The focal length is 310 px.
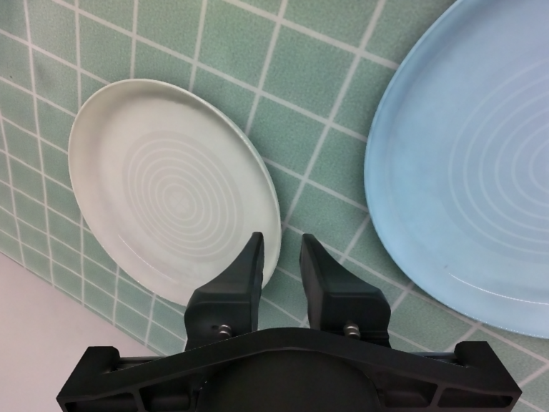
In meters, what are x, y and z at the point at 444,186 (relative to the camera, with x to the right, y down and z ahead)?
(0.093, -0.011, 0.169)

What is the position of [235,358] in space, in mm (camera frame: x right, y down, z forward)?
(-11, 44, 88)

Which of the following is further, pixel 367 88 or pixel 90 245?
pixel 90 245

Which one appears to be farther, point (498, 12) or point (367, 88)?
point (367, 88)

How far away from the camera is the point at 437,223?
0.587 feet

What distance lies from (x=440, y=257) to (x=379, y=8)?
14.1 centimetres

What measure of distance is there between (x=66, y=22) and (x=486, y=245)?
12.13 inches

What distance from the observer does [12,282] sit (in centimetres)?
37.5

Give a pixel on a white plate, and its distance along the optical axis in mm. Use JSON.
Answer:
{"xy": [205, 189], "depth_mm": 229}

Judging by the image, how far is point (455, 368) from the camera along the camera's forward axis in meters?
0.099

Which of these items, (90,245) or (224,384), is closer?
(224,384)

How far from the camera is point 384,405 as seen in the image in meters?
0.099

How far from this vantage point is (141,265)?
286 mm

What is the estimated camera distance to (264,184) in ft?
0.686

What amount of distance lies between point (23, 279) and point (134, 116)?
30.4 centimetres

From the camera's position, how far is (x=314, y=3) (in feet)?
0.521

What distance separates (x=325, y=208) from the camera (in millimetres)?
206

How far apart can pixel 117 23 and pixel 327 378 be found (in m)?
0.236
